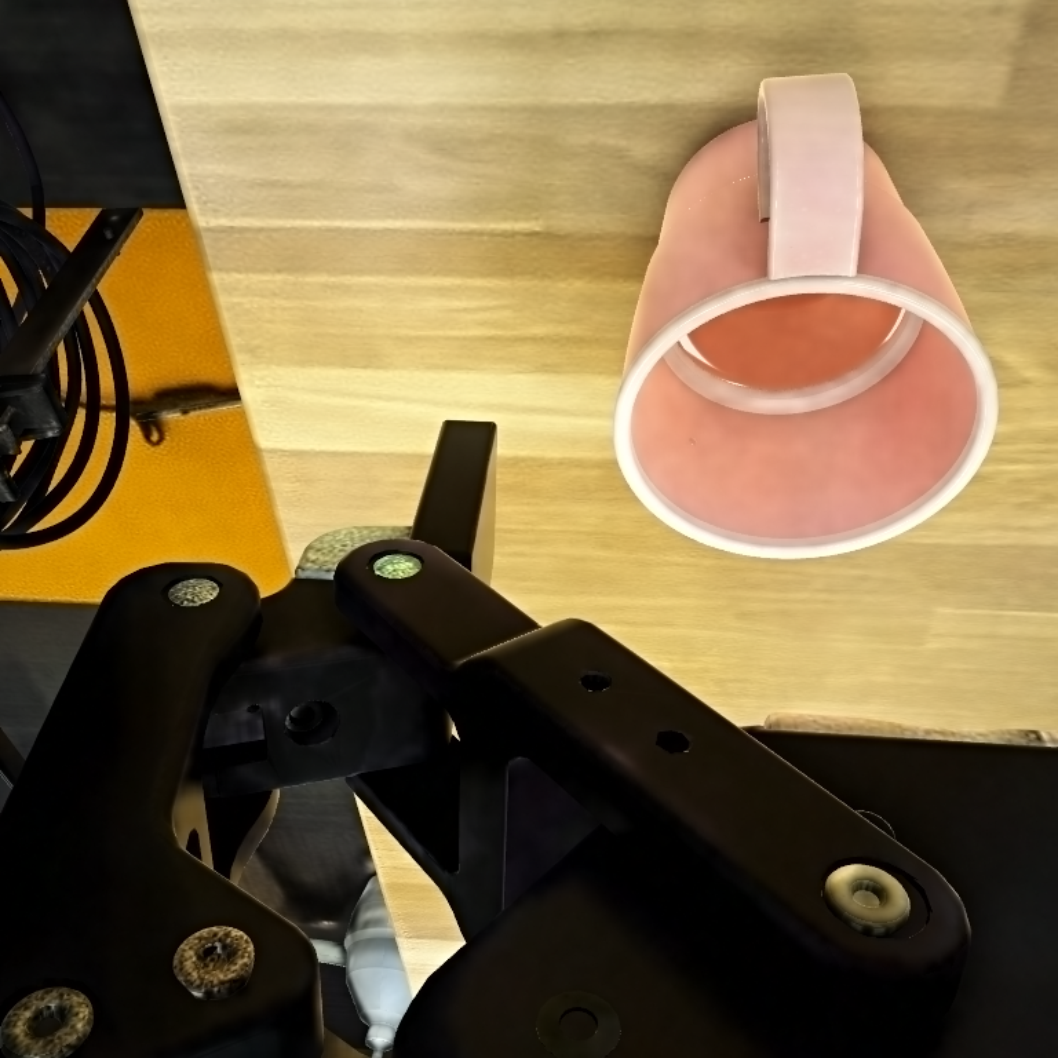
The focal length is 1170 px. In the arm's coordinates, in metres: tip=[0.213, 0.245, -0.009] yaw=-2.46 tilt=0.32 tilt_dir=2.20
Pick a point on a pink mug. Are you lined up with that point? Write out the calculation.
Pink mug: pixel (818, 407)
Where the gripper would land: (776, 224)
Error right in the picture ≈ 0.015 m
Error up in the picture ≈ -0.038 m
Picture right, in the arm's axes = (cos(yaw), sin(yaw)) = (cos(-2.46), sin(-2.46)) = (-0.777, -0.630)
Picture up, in the arm's axes = (-sin(yaw), cos(yaw)) = (0.630, -0.777)
Move = error right × picture right + error up × picture up = 0.015 × (-0.777, -0.630) + (-0.038) × (0.630, -0.777) = (-0.036, 0.020) m
Target = tip + move = (0.213, 0.245) + (-0.036, 0.020) = (0.177, 0.265) m
Length of the move = √((-0.036)² + 0.020²) = 0.041 m
Lined up (within 0.02 m)? 0.041 ≥ 0.02, so no
